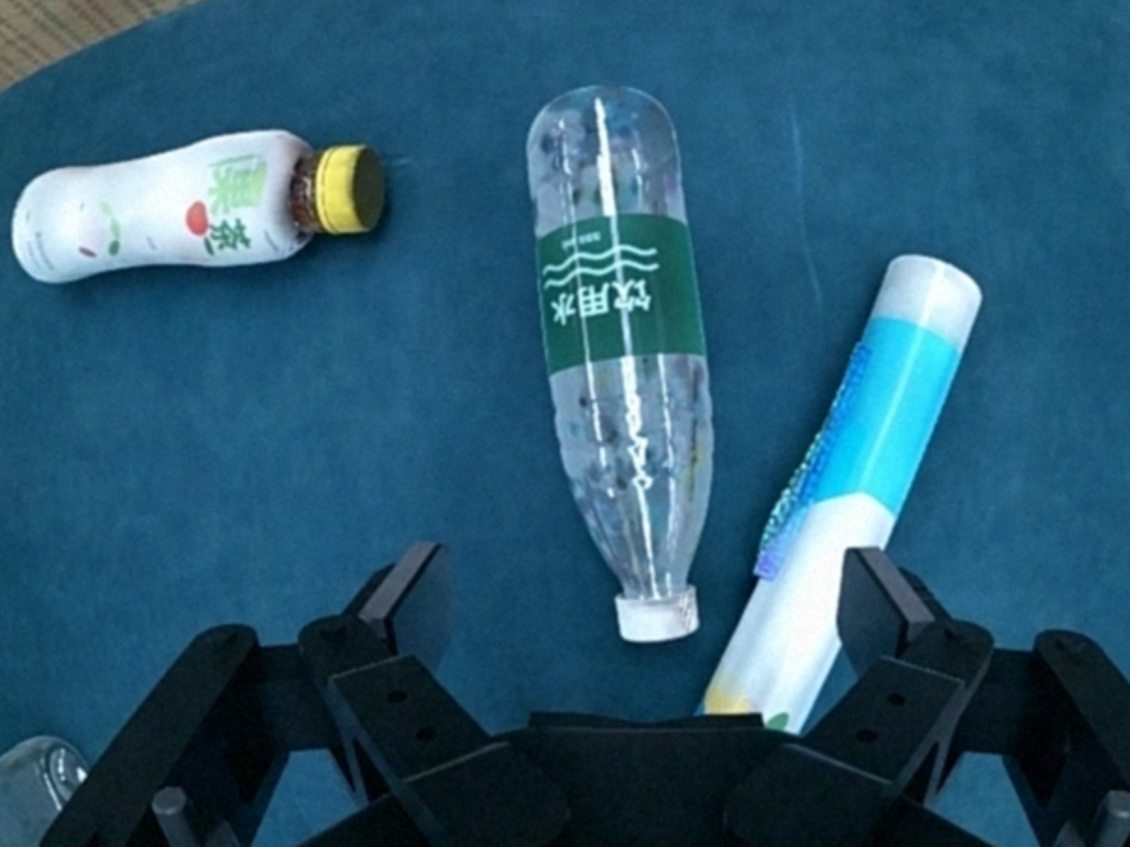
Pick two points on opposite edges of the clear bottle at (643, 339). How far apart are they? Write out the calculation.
Actual size ≈ 6.2 cm
Opposite edges: (545, 351), (704, 333)
Size in pixels = √((704 − 545)² + (351 − 333)²) = 160 px
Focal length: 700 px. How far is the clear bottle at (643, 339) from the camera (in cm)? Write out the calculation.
Depth = focal length × actual size ÷ size in pixels = 700 × 6.2 ÷ 160 = 27.1 cm
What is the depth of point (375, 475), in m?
0.311
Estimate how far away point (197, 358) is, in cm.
30.9
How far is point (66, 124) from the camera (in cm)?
30.9
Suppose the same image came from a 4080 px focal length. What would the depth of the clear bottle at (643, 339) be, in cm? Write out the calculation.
Depth = focal length × actual size ÷ size in pixels = 4080 × 6.2 ÷ 160 = 158.1 cm
